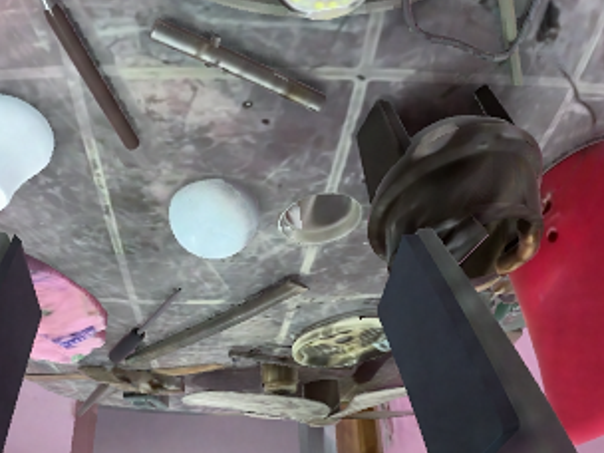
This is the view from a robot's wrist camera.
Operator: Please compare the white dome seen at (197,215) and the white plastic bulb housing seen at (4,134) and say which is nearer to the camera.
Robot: the white plastic bulb housing
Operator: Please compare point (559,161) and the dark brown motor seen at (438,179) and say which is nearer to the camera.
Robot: the dark brown motor seen at (438,179)
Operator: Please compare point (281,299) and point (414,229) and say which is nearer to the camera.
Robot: point (414,229)
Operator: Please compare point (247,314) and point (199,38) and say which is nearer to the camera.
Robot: point (199,38)
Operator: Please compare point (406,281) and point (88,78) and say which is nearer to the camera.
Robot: point (406,281)
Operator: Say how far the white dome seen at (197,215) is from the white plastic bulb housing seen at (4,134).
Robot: 117 millimetres
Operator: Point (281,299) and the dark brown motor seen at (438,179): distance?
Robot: 214 millimetres
